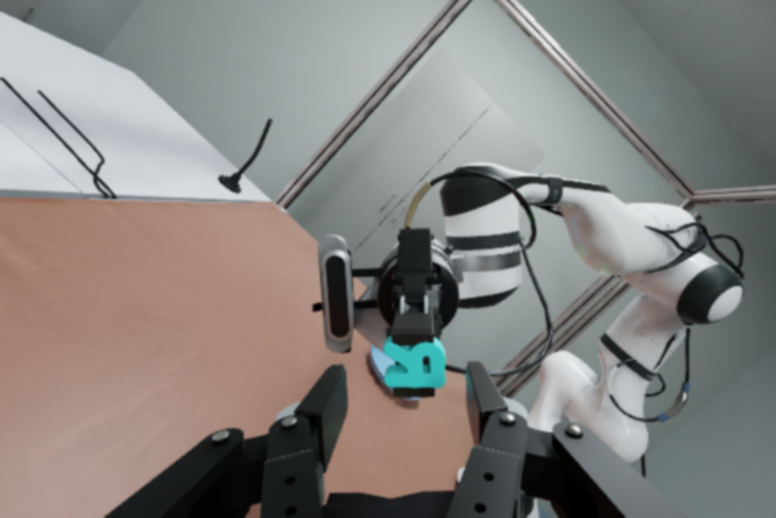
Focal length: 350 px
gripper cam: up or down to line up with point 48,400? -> Down, as the camera sees it.
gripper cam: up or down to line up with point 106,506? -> Down, as the camera sees it.
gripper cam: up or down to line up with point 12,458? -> Down, as the camera sees it.
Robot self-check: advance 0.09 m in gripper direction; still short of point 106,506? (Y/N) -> Y.
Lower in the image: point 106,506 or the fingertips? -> Point 106,506 is lower in the image.
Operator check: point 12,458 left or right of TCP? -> Left for point 12,458.
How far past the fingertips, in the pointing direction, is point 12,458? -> 0.130 m more.
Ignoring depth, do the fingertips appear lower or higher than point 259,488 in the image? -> In the image, the fingertips appear higher than point 259,488.
